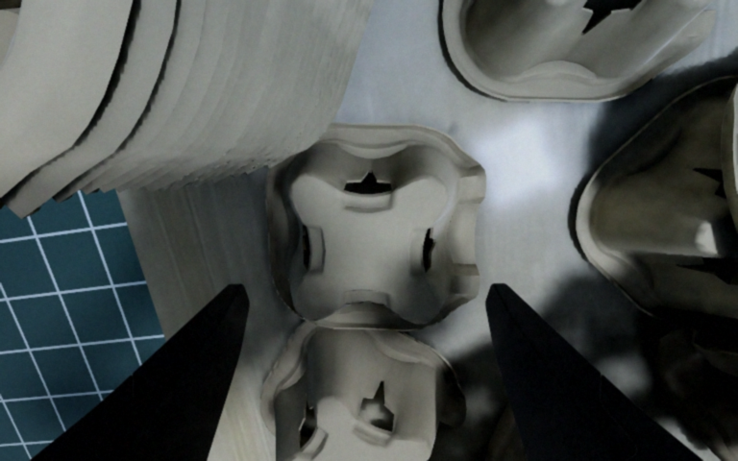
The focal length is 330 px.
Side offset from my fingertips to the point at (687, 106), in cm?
Looks like 15 centimetres right.
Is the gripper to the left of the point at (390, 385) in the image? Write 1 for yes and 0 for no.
1
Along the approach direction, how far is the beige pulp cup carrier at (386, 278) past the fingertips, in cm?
About 2 centimetres.
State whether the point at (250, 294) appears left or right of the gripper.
Left, I think.
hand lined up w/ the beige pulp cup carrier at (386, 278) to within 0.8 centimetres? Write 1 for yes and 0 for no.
0
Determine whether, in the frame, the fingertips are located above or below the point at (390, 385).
In the frame, the fingertips are above the point at (390, 385).
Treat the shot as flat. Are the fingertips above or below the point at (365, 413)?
In the shot, the fingertips are above the point at (365, 413).
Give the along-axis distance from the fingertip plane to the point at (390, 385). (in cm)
Around 2 centimetres to go.
